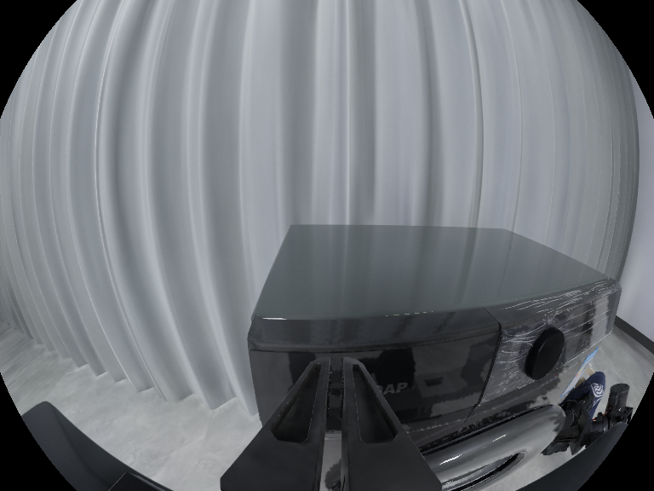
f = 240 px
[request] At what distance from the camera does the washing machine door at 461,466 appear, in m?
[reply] 0.164 meters
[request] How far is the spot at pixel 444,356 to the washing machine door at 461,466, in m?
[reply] 0.178 meters
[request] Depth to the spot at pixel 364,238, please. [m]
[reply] 0.430 meters
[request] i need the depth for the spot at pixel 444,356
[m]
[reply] 0.164 meters
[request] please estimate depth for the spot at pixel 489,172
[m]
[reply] 0.706 meters
